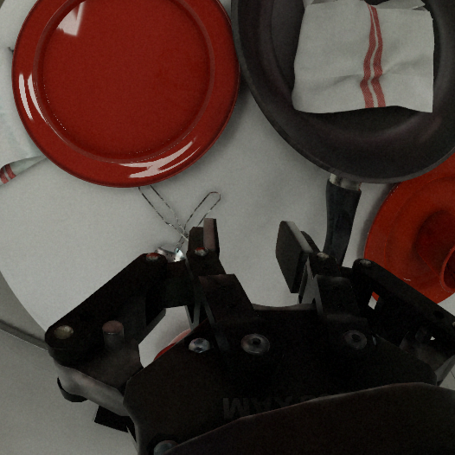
finger alignment to the white red striped towel located at (x=328, y=62): right 4.1 in, then up 4.5 in
shift to point the gripper at the red mug located at (x=444, y=247): right 11.1 in, then down 3.1 in
end effector tip to the spot at pixel (x=143, y=111) distance: 8.8 in
sideways offset of the spot at pixel (x=164, y=253) from fingertips: left 2.7 in
the white red striped towel located at (x=328, y=62) range from camera: 11.1 in
the red mug located at (x=444, y=247) along-axis offset from the fingertips: 5.1 in
